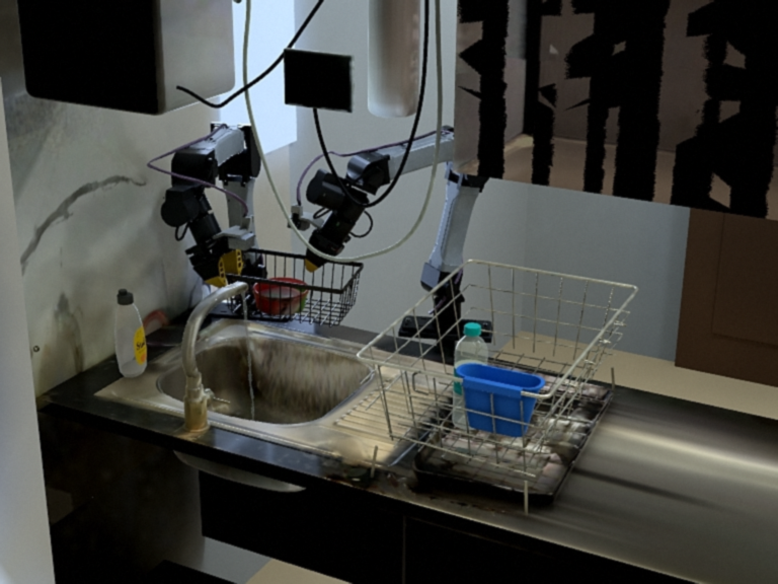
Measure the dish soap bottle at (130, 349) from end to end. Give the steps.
Physical size ≈ 15.5 cm
Edges: (127, 305), (133, 377)
Size in pixels = √((133 - 127)² + (377 - 305)²) = 72 px
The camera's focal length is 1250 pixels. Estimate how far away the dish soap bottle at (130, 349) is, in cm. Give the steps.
Distance = focal length · physical size / size in pixels = 1250 · 15.5 / 72 = 269.1 cm
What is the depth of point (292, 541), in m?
2.993
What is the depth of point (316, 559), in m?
2.974
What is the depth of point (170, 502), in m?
2.981
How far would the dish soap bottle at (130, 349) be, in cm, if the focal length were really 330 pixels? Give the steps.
Distance = focal length · physical size / size in pixels = 330 · 15.5 / 72 = 71.0 cm
